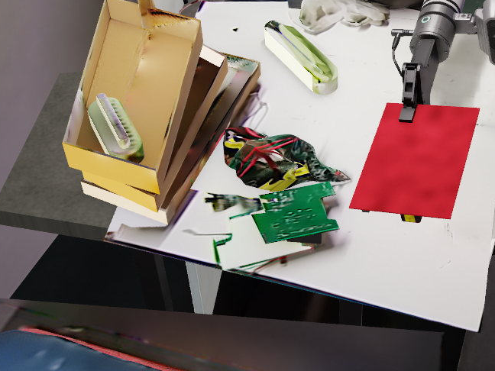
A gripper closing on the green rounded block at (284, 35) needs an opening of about 5 cm.
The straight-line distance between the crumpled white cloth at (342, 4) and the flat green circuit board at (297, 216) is 49 cm.
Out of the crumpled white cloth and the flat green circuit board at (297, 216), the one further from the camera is the crumpled white cloth.
